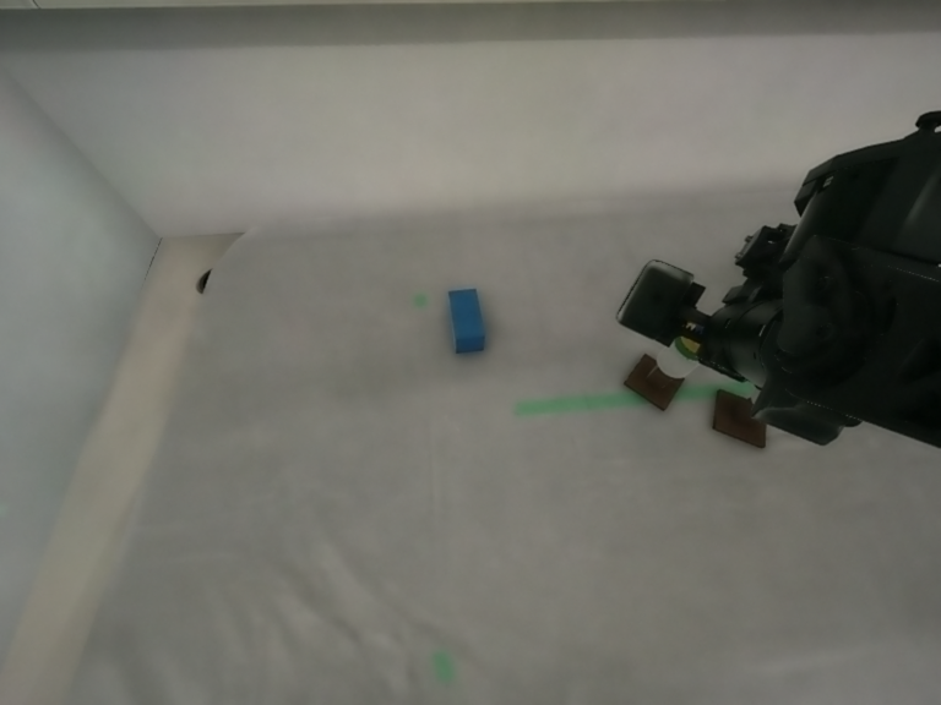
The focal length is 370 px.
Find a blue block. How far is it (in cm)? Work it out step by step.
Pixel: (466, 339)
Edges: (462, 290), (471, 352)
Span in pixels = √((471 - 462)² + (352 - 290)²) = 63 px
True span ≈ 8.9 cm
Distance = focal length × true span / span in pixels = 370 × 8.9 / 63 = 52.3 cm
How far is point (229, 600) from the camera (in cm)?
36.3
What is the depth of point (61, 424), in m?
0.415
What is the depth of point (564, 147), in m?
0.568
